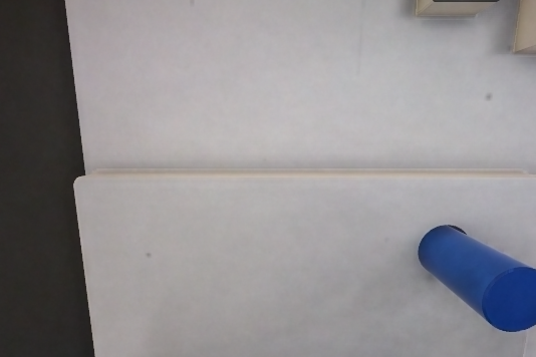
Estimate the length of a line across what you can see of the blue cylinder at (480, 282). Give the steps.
Actual size ~ 1.6 cm
Edges: (469, 306), (497, 250)
Apparent size = sqrt((497 - 469)**2 + (306 - 250)**2) = 63 px
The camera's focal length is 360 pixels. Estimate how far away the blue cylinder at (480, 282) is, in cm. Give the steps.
Distance = focal length * actual size / apparent size = 360 * 1.6 / 63 = 9.1 cm
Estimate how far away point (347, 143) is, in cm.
12.4
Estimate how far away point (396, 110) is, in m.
0.12
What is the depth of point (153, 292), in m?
0.12
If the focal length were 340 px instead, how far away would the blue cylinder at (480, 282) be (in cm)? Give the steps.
Distance = focal length * actual size / apparent size = 340 * 1.6 / 63 = 8.6 cm
